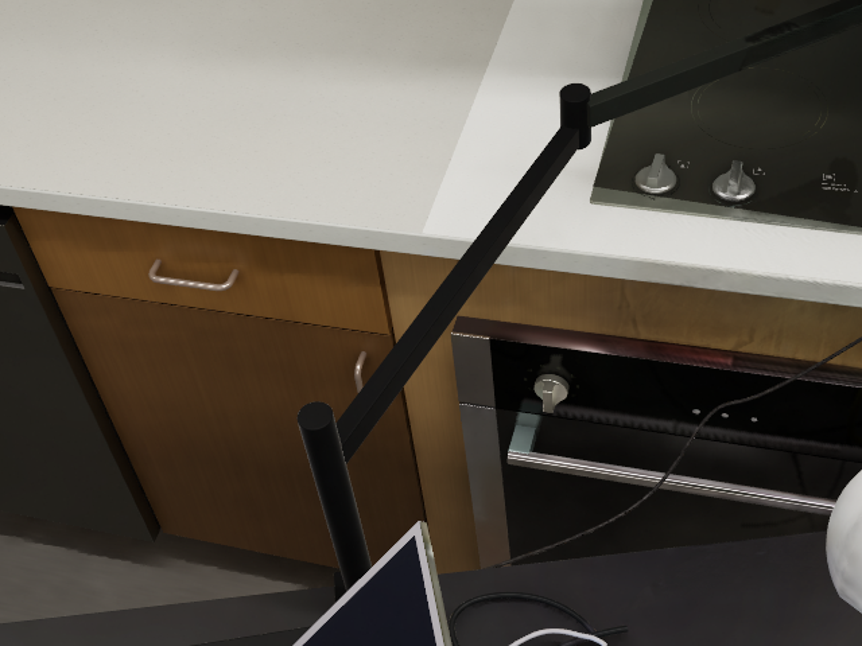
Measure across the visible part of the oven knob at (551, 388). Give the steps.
Actual span ≈ 4.5 cm
Opposite edges: (551, 373), (551, 413)
Span in the image = 413 - 373 = 40 px
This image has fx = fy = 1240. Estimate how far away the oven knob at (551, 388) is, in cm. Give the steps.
Depth = focal length * actual span / span in the image = 1240 * 4.5 / 40 = 139.5 cm
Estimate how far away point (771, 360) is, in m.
1.295
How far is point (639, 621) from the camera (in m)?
1.112
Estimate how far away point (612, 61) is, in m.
1.450
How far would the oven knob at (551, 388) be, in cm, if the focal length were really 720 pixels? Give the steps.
Depth = focal length * actual span / span in the image = 720 * 4.5 / 40 = 81.0 cm
